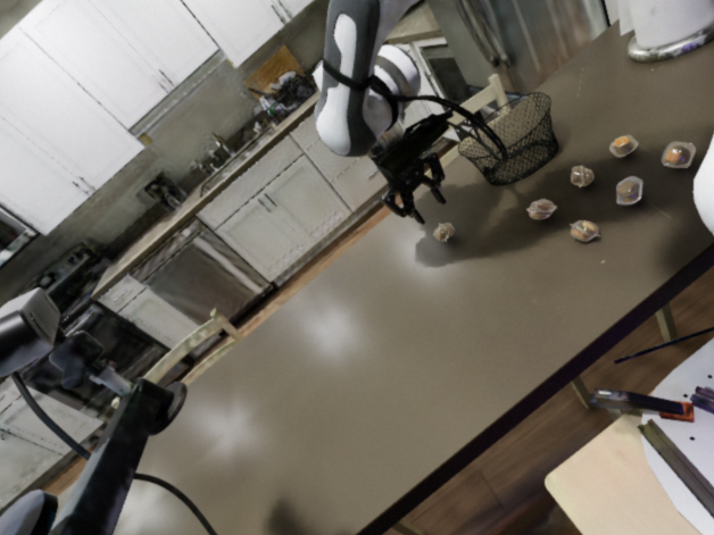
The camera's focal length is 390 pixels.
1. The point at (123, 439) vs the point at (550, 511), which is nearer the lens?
The point at (123, 439).
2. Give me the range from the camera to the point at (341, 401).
Around 723 millimetres.
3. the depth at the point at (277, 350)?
Around 957 millimetres.
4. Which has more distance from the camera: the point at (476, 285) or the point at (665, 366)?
The point at (665, 366).
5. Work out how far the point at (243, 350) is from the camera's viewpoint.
Around 1054 millimetres.
